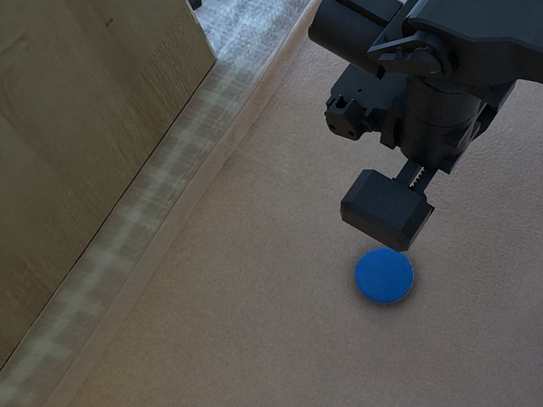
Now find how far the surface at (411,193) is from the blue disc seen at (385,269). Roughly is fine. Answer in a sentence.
Taking depth into account, the blue disc seen at (385,269) and the surface at (411,193) are 7 inches apart.
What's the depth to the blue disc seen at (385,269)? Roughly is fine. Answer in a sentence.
The blue disc seen at (385,269) appears at a camera distance of 38 inches.
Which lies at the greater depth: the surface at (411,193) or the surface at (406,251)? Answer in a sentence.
When the surface at (411,193) and the surface at (406,251) are compared by camera distance, the farther is the surface at (406,251).
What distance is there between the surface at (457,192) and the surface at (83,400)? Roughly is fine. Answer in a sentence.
The vector from the surface at (457,192) to the surface at (83,400) has a length of 16 inches.
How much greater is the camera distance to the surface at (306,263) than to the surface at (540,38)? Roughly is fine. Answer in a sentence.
Compared with the surface at (540,38), the surface at (306,263) is farther from the lens by 14 inches.
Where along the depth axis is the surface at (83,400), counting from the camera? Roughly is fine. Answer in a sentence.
The camera's distance to the surface at (83,400) comes out to 38 inches.
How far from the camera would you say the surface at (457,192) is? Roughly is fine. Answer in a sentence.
The surface at (457,192) lies at roughly 40 inches from the camera.
